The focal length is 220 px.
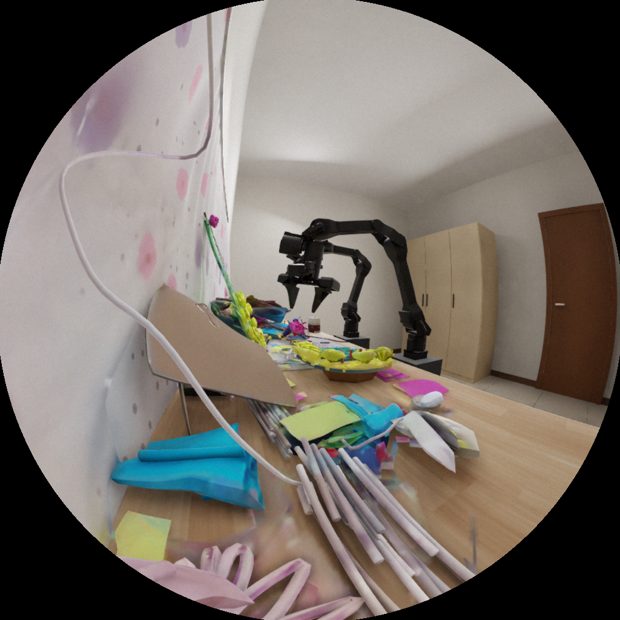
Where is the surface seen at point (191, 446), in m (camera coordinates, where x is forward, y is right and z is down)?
(0.171, -0.124, 0.143)

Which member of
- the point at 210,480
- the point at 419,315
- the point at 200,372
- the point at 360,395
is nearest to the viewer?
the point at 210,480

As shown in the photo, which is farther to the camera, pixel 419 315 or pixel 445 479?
pixel 419 315

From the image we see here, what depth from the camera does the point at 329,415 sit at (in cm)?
27.5

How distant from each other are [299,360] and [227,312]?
1.318ft

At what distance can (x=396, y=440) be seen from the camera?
0.752ft

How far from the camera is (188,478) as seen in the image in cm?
12.1

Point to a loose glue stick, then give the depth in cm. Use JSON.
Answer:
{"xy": [309, 488], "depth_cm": 13.8}

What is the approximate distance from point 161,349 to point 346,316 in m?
0.93

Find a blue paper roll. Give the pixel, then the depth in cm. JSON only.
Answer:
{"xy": [197, 464], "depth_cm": 14.0}

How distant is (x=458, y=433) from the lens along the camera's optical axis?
0.18 meters

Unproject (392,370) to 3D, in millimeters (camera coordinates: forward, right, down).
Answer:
(532, 218, 160)

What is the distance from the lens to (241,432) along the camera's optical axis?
250 mm

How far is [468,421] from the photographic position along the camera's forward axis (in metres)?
0.24

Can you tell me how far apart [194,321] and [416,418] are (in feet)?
1.16

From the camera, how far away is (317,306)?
1.996 ft

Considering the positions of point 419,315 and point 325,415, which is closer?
point 325,415

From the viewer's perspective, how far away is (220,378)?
252 millimetres

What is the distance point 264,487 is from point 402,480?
14.0 centimetres
